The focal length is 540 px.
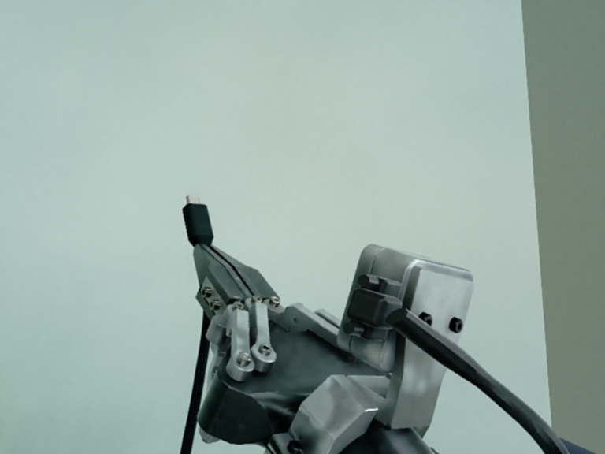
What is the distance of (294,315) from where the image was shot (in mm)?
253

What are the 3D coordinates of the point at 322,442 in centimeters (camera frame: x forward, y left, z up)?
(18.3, -0.7, -7.3)

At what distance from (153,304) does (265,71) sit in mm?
207

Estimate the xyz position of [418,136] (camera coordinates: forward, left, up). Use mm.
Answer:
(463, -99, 77)

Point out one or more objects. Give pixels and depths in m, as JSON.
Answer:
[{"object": "small black plug", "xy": [197, 217], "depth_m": 0.309}]

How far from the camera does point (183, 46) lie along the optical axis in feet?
1.433

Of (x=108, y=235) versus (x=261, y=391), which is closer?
(x=261, y=391)

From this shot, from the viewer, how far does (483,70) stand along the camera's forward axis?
18.99 inches

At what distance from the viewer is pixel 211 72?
0.438 meters

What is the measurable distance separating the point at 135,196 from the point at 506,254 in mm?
309

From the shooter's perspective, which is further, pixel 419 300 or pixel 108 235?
pixel 108 235

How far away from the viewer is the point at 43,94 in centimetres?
41.2

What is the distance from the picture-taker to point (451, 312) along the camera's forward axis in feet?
0.641

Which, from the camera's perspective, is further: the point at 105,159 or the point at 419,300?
the point at 105,159

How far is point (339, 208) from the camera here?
0.442 meters

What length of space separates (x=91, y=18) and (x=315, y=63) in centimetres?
18.1

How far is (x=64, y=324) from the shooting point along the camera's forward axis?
15.47 inches

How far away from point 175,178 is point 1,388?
0.193 m
